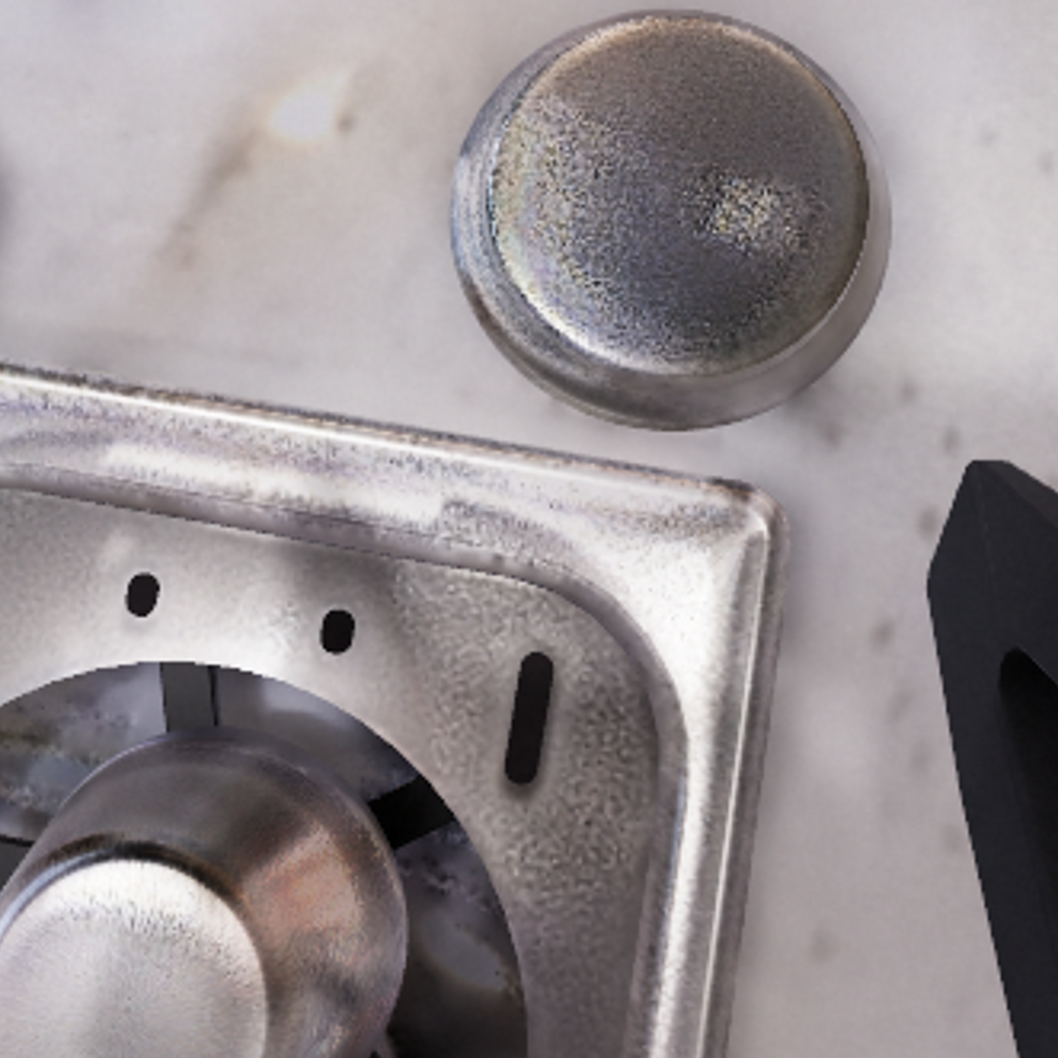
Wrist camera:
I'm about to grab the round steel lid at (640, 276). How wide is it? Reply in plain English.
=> I'd put it at 70 mm.
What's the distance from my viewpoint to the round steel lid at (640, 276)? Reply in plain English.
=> Roughly 222 mm from the viewpoint.
